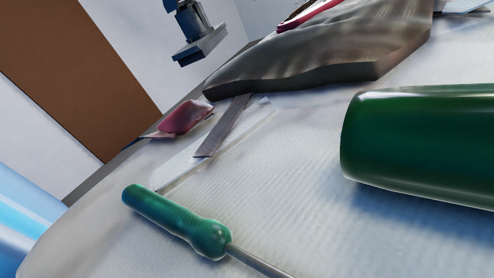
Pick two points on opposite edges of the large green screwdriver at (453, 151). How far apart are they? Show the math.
Real span ≈ 2.2 cm
Endpoints: (453, 83), (453, 203)
Apparent span = 203 - 83 = 120 px
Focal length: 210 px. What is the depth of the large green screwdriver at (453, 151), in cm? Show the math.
Depth = focal length * real span / apparent span = 210 * 2.2 / 120 = 3.9 cm
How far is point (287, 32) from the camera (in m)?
0.141
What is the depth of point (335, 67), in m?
0.090
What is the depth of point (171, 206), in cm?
6.5
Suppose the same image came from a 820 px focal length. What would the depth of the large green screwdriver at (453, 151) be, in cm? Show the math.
Depth = focal length * real span / apparent span = 820 * 2.2 / 120 = 15.0 cm
